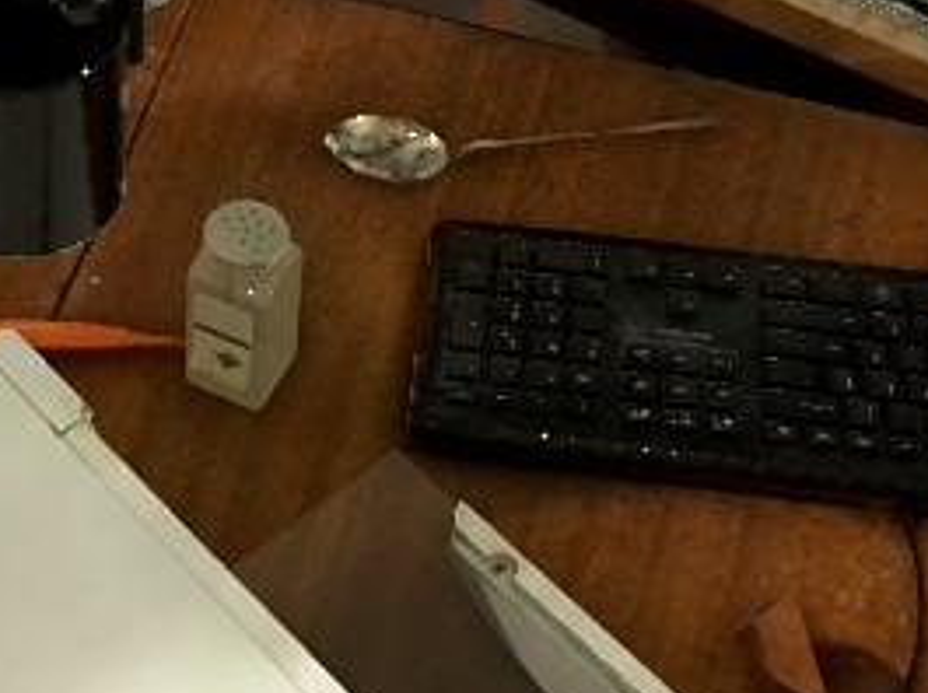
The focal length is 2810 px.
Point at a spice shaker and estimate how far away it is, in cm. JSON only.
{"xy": [236, 309], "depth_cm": 129.5}
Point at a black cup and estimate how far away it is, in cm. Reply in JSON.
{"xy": [57, 180], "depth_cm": 105.9}
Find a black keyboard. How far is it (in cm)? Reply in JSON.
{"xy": [751, 348], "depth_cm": 135.2}
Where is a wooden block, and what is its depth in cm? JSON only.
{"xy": [765, 645], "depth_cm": 122.9}
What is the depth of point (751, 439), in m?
1.31
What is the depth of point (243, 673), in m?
1.01
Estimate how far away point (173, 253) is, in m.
1.41
